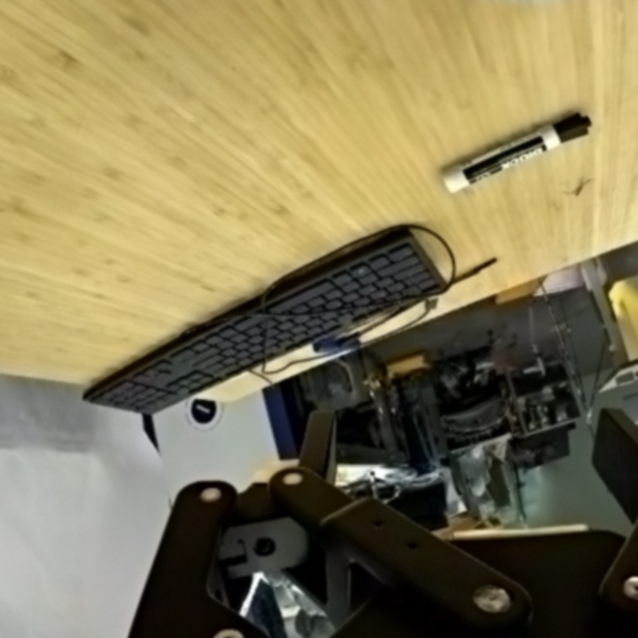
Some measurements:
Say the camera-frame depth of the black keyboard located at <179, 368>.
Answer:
Close to 584 mm.
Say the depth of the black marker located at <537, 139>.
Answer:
Close to 343 mm.
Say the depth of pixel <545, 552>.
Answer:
Close to 83 mm.
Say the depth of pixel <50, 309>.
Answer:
Close to 417 mm.
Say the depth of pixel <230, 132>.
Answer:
Close to 297 mm.
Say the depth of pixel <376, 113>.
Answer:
Close to 310 mm.
